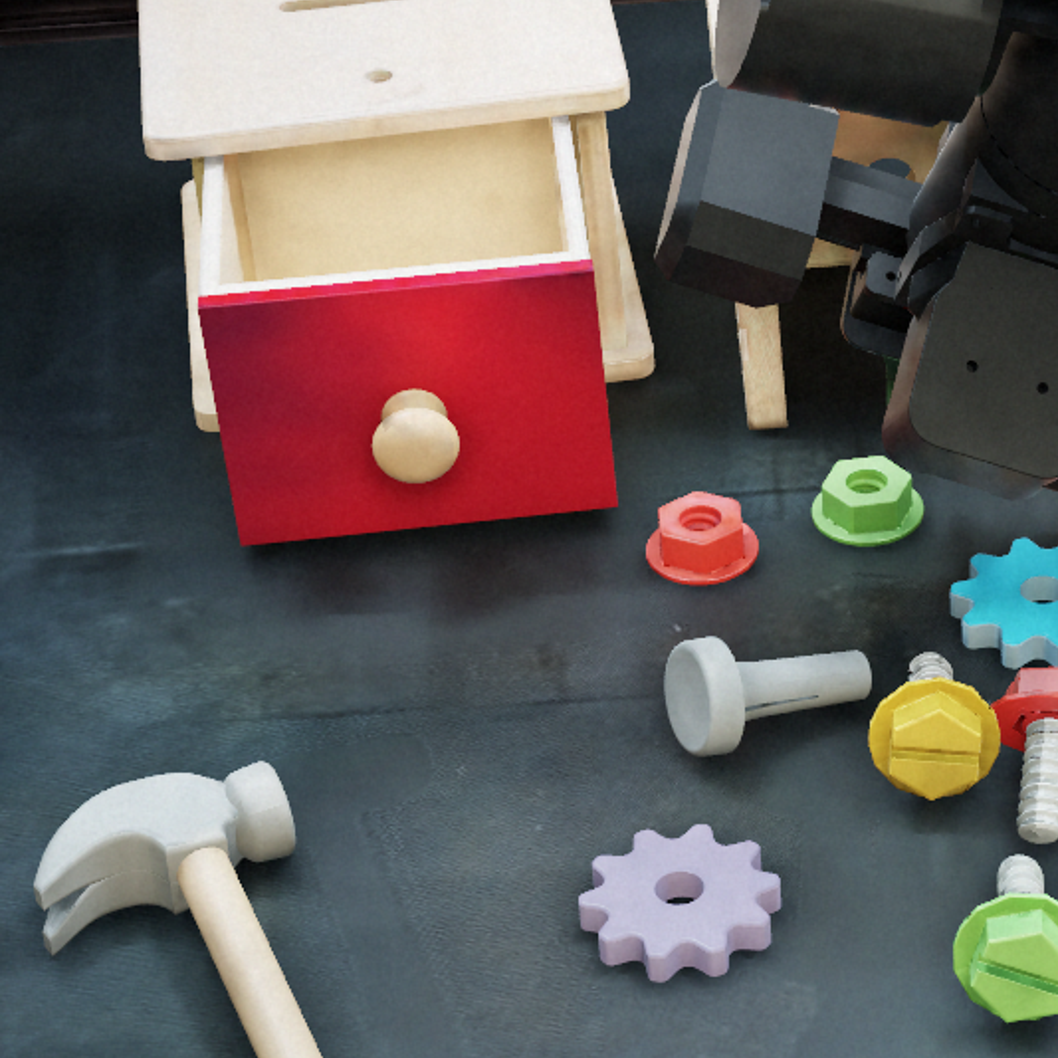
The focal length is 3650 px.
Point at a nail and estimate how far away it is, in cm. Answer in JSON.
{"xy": [704, 668], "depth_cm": 101.2}
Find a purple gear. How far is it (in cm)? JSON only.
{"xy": [658, 930], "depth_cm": 96.1}
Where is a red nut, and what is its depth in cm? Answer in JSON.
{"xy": [696, 522], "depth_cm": 111.0}
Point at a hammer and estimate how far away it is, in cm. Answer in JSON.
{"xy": [92, 862], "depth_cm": 97.4}
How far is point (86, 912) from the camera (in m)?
0.981
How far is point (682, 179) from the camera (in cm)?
100.1
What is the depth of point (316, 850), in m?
1.008
